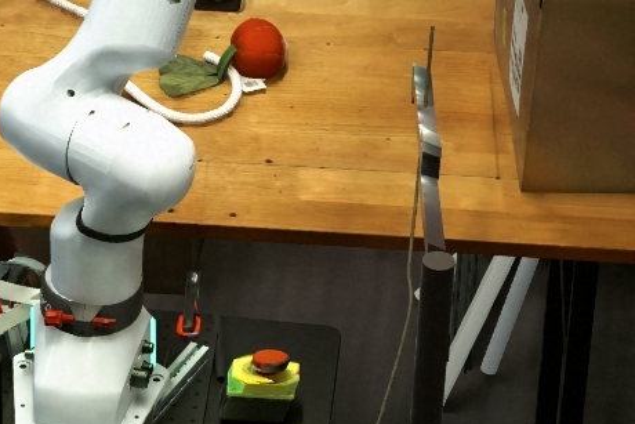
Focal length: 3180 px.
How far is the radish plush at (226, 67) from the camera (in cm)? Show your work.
Physical span ≈ 17.6 cm
Opposite edges: (169, 96), (284, 39)
Span in the image = √((284 - 169)² + (96 - 39)²) = 128 px
Distance = focal length · physical span / span in the image = 3180 · 17.6 / 128 = 437.3 cm
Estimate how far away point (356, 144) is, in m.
4.198
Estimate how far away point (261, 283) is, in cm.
544.0
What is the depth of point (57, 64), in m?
3.573
